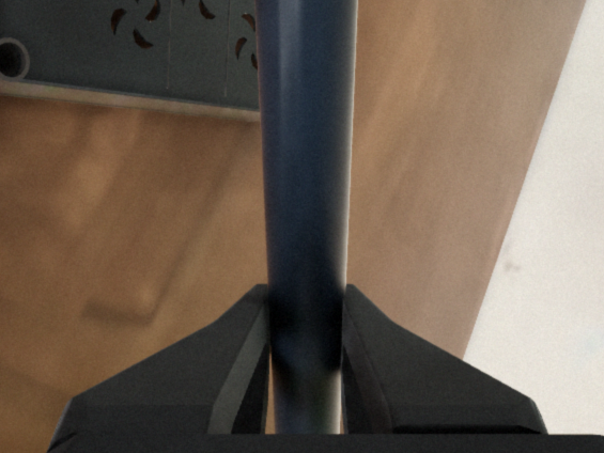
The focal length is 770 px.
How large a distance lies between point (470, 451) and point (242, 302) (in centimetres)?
6.9

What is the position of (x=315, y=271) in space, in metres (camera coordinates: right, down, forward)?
(0.003, 0.009, 0.144)

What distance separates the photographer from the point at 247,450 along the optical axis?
9.0 centimetres

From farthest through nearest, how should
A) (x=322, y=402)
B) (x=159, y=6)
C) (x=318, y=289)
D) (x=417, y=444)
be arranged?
(x=159, y=6)
(x=322, y=402)
(x=318, y=289)
(x=417, y=444)

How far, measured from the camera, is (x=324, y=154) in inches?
5.05

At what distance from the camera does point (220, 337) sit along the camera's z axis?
0.126 meters

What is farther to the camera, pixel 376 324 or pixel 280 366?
pixel 280 366

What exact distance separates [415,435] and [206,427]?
2.5 centimetres

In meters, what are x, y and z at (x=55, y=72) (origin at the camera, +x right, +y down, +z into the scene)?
(-0.100, -0.063, 0.313)

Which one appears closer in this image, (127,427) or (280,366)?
(127,427)

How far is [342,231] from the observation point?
143 mm

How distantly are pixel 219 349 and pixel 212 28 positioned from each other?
289 millimetres

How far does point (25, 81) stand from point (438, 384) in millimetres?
246

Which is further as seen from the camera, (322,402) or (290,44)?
(322,402)

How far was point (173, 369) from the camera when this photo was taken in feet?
0.359

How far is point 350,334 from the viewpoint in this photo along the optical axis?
141 millimetres

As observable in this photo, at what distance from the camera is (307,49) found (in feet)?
0.379

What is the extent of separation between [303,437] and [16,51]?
254 millimetres

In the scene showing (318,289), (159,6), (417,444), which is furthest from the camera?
(159,6)

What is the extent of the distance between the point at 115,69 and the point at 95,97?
1.02 inches

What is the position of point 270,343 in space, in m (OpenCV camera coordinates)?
(-0.007, 0.025, 0.166)

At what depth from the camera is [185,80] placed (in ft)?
1.214

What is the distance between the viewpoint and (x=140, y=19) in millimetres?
345
